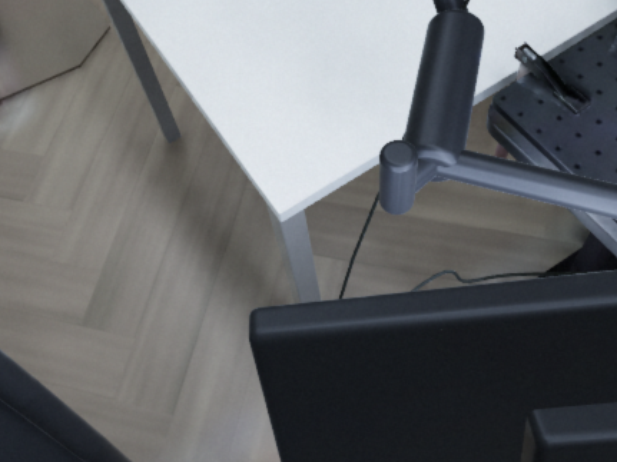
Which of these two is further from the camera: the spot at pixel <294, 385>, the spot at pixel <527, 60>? spot at pixel <527, 60>
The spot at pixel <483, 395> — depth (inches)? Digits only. 14.2
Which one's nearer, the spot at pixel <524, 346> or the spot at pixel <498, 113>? spot at pixel <524, 346>
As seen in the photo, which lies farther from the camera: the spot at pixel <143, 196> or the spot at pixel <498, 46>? spot at pixel <143, 196>
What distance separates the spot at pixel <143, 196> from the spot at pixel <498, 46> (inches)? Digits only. 42.0
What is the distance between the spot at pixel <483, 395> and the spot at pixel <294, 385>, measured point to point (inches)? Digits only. 3.7
